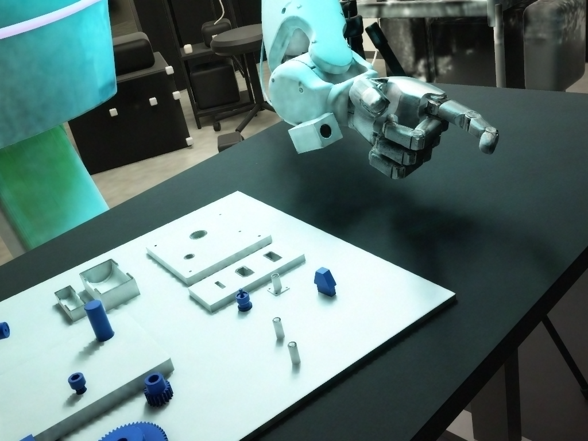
[request] What's the distance from my viewpoint to the small blue toothed cylinder @ (159,395)? Measure in mm.
[reply] 522 mm.
[request] In this picture, how far from the camera is the small blue fastener @ (75,379)? Measure in mm.
[reply] 538 mm.
[request] Which has the lower depth value, the point at (81,279) or the point at (328,333)?
[reply] The point at (328,333).
